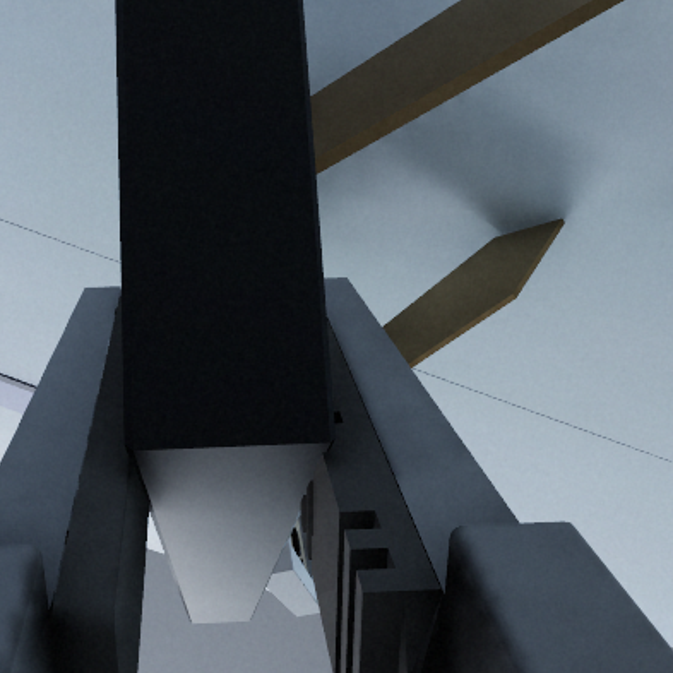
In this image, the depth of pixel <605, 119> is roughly 34.8cm.
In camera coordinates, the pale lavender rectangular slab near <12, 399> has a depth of 117.8cm.
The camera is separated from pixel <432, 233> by 45.7cm.
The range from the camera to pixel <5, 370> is 103.7cm.
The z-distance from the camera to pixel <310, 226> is 6.4cm.
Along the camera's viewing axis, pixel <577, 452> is 69.5cm out.
